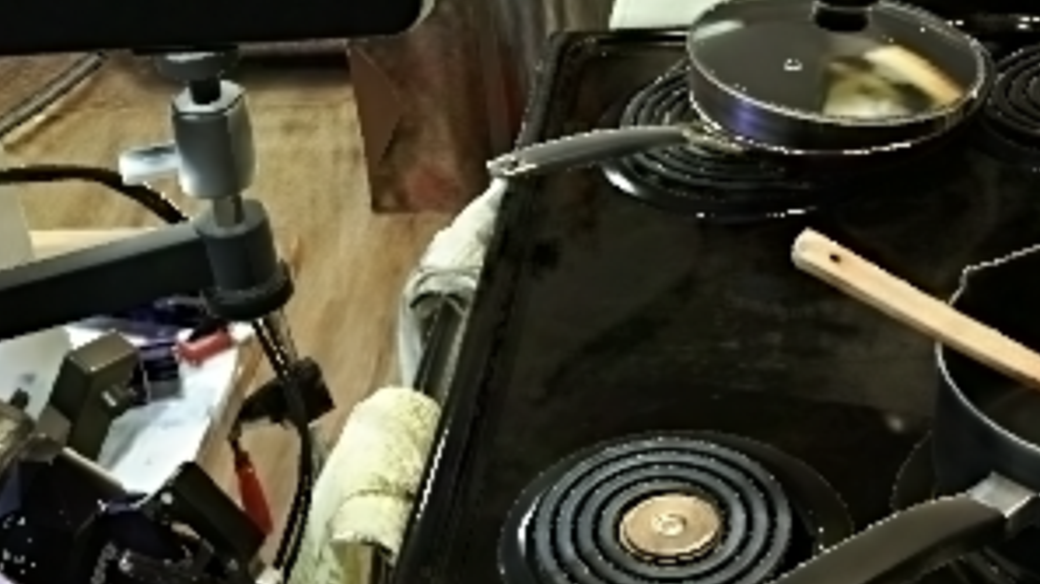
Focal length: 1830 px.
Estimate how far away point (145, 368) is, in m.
1.41
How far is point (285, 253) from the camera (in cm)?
156.3
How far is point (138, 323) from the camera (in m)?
1.49
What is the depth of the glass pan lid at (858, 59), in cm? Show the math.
Physical size: about 20.4 cm
Opposite edges: (689, 59), (983, 59)
Size in the image = 983 - 689 = 294 px
Distance = focal length * physical size / size in the image = 1830 * 20.4 / 294 = 127.0 cm
